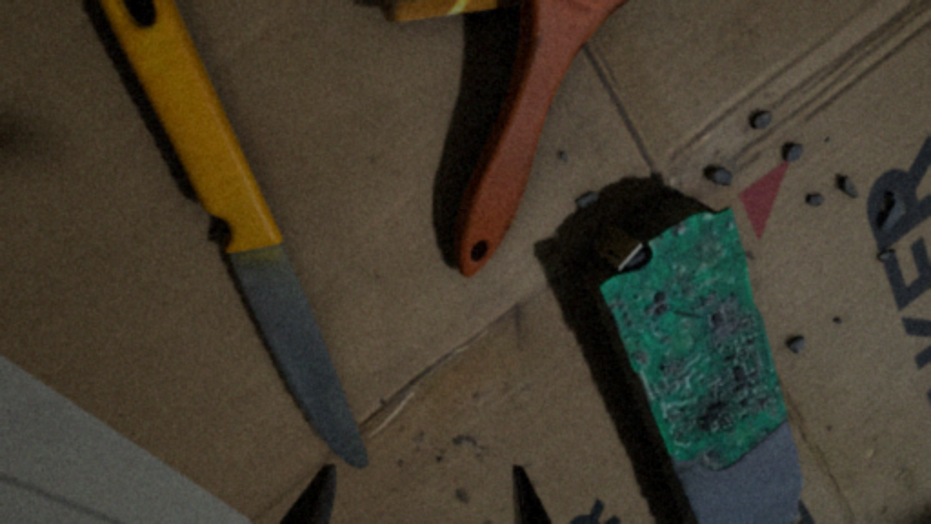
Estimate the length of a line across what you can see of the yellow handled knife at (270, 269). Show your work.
True size ≈ 20.5 cm
Opposite edges: (148, 25), (367, 463)
Size in pixels = √((367 - 148)² + (463 - 25)²) = 490 px
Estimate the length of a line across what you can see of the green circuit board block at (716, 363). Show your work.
True size ≈ 7.2 cm
Opposite edges: (631, 388), (770, 348)
Size in pixels = √((770 - 631)² + (388 - 348)²) = 145 px
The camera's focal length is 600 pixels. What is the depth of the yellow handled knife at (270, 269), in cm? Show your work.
Depth = focal length · true size / size in pixels = 600 · 20.5 / 490 = 25.1 cm
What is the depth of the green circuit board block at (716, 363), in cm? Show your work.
Depth = focal length · true size / size in pixels = 600 · 7.2 / 145 = 29.8 cm
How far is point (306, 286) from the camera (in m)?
0.253
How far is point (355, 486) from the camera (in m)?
0.302
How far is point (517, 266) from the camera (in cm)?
27.8
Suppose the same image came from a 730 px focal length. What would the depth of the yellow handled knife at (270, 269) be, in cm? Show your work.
Depth = focal length · true size / size in pixels = 730 · 20.5 / 490 = 30.5 cm
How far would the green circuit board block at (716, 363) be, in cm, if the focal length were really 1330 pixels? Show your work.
Depth = focal length · true size / size in pixels = 1330 · 7.2 / 145 = 66.0 cm
